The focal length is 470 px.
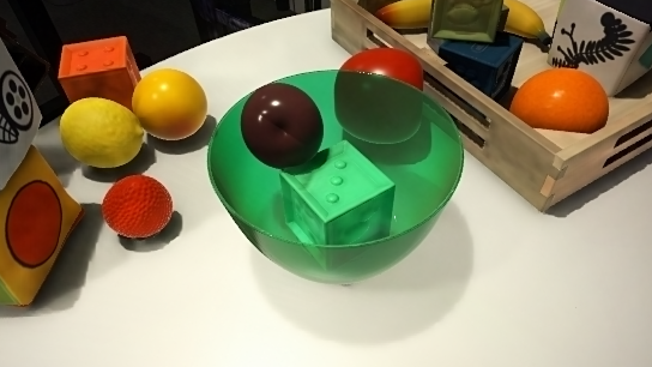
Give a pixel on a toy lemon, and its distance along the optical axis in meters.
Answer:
(89, 122), 0.360 meters

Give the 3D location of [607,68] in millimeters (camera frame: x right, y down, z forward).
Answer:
(252, -102, 417)

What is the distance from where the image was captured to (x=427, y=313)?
0.29 metres

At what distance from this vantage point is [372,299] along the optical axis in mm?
303

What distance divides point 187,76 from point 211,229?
136mm

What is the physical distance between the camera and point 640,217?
0.34m

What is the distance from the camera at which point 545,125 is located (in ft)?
1.11

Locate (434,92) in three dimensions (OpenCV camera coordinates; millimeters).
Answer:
(93, -77, 402)

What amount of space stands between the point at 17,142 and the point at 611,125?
0.39 meters

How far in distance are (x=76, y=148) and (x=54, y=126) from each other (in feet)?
0.31

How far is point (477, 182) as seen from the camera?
1.216 ft

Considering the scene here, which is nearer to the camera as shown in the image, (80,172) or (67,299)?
(67,299)

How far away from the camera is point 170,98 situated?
0.38 meters

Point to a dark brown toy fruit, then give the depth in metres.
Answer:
(281, 133), 0.293 metres

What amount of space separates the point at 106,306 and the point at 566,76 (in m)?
0.35

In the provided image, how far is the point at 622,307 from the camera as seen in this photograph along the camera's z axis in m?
0.29

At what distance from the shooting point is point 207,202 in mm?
367

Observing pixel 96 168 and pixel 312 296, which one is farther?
pixel 96 168

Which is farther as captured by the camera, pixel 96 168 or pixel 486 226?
pixel 96 168

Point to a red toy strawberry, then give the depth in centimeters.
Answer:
(137, 220), 31.9 centimeters
